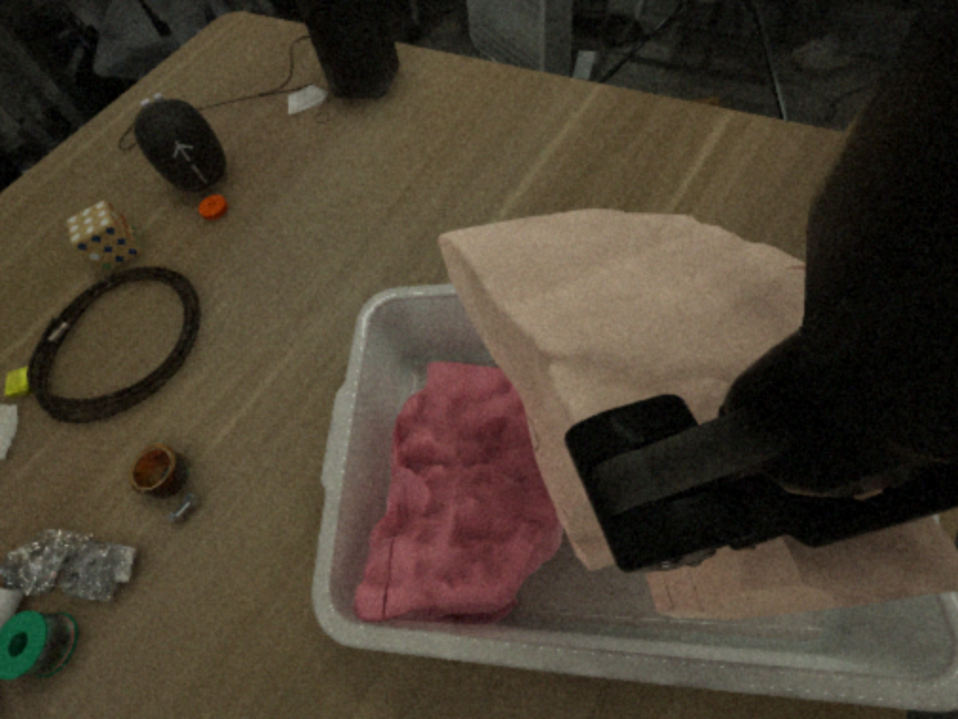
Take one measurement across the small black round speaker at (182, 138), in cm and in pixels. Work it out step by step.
Actual size: about 9.3 cm
Opposite edges: (159, 172), (200, 114)
Size in pixels = sqrt((200 - 159)^2 + (172 - 114)^2) = 71 px
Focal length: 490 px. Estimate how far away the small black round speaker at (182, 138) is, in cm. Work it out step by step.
Distance from the camera = focal length * actual size / size in pixels = 490 * 9.3 / 71 = 64.2 cm
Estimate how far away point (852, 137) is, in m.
0.06
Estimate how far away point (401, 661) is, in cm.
37.0
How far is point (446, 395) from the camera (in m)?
0.42
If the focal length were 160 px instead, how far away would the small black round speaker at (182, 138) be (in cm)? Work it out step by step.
Distance from the camera = focal length * actual size / size in pixels = 160 * 9.3 / 71 = 21.0 cm
